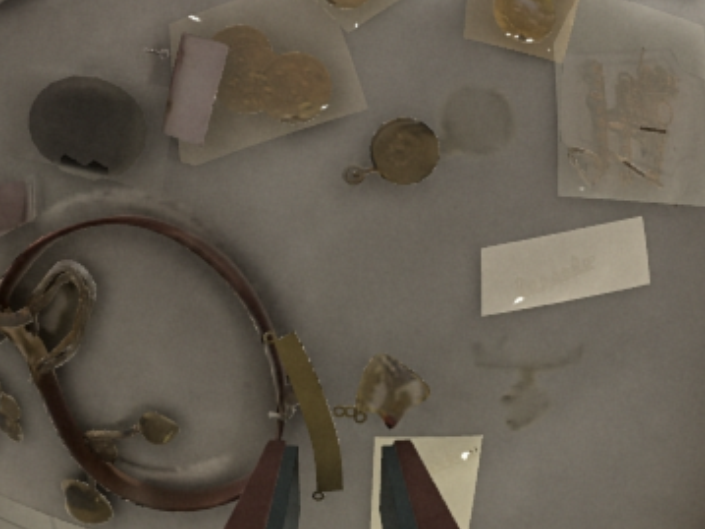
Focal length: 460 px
d(the gold bar pendant at pixel x=295, y=354, pixel x=224, y=465): 4 in.
pixel x=122, y=490 depth estimate: 6 in.
estimated depth of the gold bar pendant at pixel x=295, y=354: 4 in.
Distance (pixel x=167, y=472, pixel x=425, y=337): 5 in.
pixel x=118, y=56/pixel x=224, y=465 closer to camera: Pixel x=118, y=56.
distance from camera to pixel x=167, y=472: 6 in.
depth at pixel x=362, y=282: 6 in.
measured depth of pixel x=425, y=337: 6 in.
